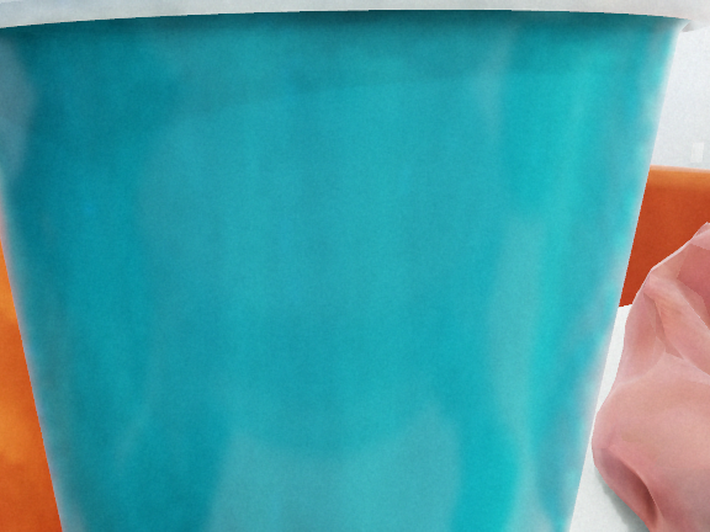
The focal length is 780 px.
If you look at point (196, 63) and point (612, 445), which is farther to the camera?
point (612, 445)

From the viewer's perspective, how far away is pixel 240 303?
2.69 inches

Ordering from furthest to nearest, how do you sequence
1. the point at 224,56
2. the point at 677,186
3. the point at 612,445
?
the point at 677,186 → the point at 612,445 → the point at 224,56

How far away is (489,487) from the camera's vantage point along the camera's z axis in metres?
0.08

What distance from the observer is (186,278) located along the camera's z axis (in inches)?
2.70

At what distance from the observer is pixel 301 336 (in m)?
0.07

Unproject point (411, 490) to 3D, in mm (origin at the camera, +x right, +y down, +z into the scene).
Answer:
(5, 22, 76)

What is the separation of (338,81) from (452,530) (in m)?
0.05

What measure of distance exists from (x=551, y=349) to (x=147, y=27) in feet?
0.16

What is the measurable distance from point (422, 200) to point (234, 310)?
0.75 inches

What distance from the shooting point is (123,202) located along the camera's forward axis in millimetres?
68

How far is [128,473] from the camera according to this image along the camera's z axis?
7.9 centimetres

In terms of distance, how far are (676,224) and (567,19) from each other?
2.655ft

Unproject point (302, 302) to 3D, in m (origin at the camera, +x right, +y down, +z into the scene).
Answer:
(-0.005, 0.003, 0.068)

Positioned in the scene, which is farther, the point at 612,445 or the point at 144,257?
the point at 612,445

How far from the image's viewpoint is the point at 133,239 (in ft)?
0.23

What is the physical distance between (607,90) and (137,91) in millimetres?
42

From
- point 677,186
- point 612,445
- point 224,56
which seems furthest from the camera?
point 677,186

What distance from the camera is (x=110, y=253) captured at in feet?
0.23

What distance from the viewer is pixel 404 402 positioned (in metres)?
0.07

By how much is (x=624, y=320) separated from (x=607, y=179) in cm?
31.1

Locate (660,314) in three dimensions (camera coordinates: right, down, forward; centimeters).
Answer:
(9.1, 1.4, 23.7)

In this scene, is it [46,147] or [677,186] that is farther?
[677,186]
